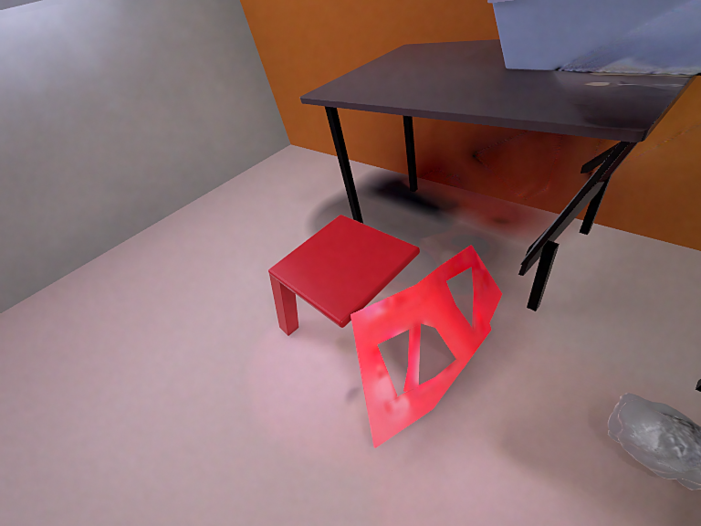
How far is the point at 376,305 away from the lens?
670mm

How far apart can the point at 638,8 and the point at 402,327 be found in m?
0.68

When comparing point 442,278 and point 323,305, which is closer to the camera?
point 323,305

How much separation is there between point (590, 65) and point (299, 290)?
0.73m

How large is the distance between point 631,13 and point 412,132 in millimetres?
777

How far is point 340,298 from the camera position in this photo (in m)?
0.68

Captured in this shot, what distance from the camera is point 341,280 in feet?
2.35

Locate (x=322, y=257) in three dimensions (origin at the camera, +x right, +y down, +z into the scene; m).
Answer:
(-0.070, -0.015, 0.791)

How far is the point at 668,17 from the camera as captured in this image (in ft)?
1.61

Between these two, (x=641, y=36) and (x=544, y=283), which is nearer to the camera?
(x=641, y=36)

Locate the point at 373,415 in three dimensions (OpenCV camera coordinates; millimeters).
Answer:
(49, 324, 669)

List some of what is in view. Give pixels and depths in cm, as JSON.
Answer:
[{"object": "red stool", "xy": [321, 279], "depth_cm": 73.3}]

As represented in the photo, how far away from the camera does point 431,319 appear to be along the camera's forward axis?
2.471 feet

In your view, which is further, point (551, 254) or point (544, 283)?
point (544, 283)

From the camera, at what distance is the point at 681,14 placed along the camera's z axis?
480 millimetres

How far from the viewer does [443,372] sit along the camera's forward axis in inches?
30.55

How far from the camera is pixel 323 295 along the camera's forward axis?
0.70 metres

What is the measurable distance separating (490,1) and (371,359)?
77.7 centimetres
